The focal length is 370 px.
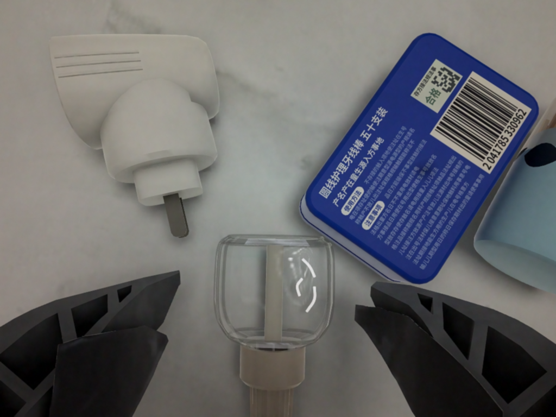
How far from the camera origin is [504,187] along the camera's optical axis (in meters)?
0.147

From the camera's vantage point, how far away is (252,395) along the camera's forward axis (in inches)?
5.49

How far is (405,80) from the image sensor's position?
5.58 inches

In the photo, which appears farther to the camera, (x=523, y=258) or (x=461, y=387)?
(x=523, y=258)

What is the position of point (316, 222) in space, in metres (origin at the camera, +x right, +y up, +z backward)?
(0.015, -0.006, -0.147)

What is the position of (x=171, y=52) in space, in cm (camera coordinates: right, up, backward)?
(-3.7, 5.5, -13.2)

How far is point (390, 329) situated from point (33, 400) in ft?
0.251

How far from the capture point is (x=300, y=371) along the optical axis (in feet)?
0.453

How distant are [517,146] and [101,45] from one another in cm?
15.2

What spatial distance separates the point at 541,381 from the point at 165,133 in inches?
4.69

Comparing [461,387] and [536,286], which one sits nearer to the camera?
[461,387]

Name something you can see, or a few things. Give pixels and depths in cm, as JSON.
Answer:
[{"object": "clear refill bottle", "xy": [275, 274], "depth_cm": 13.6}, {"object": "blue case", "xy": [427, 117], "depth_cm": 14.0}, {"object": "white plug", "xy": [149, 141], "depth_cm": 12.7}]

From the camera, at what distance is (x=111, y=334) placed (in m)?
0.074

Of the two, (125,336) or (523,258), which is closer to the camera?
(125,336)

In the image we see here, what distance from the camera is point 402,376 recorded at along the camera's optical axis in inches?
3.49

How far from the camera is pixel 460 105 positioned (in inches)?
5.54

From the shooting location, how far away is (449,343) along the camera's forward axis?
74 millimetres

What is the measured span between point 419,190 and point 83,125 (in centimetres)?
12.1
